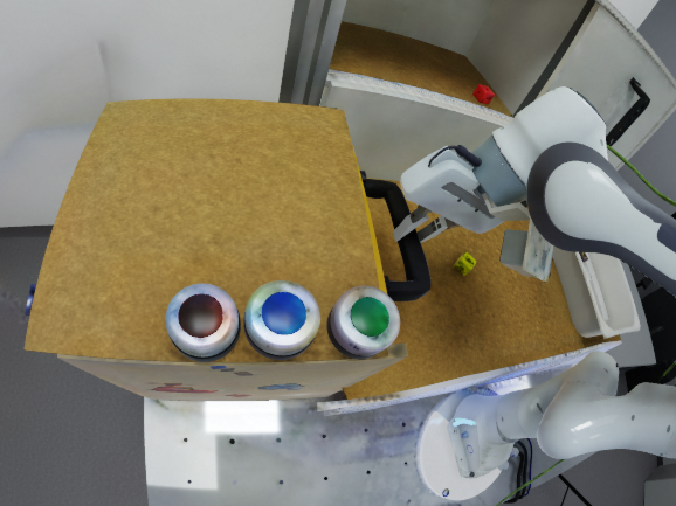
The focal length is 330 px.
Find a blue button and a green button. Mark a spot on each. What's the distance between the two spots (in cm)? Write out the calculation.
Blue button: pixel (260, 333), depth ≈ 28.9 cm
Green button: pixel (360, 349), depth ≈ 30.1 cm
Difference across the image ≈ 9.4 cm
Depth difference = 30.1 - 28.9 = 1.2 cm
Total distance = sqrt(difference across the image^2 + depth difference^2) = sqrt(9.4^2 + 1.2^2) = 9.5 cm
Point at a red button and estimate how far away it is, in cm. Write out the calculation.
Location: (229, 331)
Edges: (203, 284), (203, 361)
Apparent size = 361 - 284 = 77 px
True size ≈ 7.2 cm
Depth = focal length * true size / apparent size = 330 * 7.2 / 77 = 30.9 cm
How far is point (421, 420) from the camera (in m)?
0.712
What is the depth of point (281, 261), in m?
0.368
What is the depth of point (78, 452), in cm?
117.3
